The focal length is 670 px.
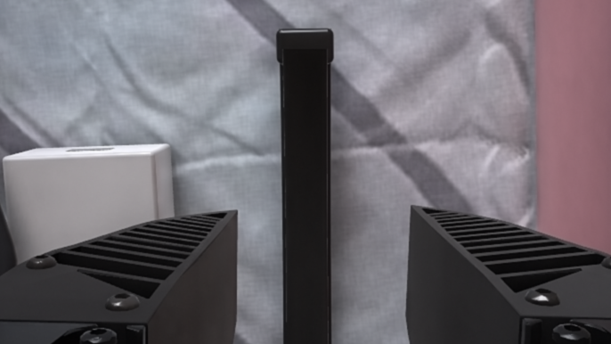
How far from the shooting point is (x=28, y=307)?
7.7cm

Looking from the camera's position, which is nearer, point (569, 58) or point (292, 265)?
point (569, 58)

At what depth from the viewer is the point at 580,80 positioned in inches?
5.87

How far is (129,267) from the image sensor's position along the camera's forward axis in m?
0.10

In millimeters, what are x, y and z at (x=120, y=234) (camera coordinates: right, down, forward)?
(-31, 10, 112)

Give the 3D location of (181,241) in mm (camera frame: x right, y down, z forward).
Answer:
(-20, 11, 108)

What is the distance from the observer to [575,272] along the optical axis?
9.1cm

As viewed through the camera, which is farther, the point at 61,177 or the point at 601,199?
the point at 61,177

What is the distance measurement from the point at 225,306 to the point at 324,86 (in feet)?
0.21

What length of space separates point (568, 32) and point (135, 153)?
4.16 inches

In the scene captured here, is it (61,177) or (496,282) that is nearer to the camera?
(496,282)

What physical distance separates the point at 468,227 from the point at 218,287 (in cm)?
4.4

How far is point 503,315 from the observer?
0.258 feet

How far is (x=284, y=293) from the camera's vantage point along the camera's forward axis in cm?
18.3

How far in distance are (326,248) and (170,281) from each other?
92mm

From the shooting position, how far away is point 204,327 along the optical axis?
0.10 m

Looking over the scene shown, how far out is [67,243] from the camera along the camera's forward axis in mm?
165
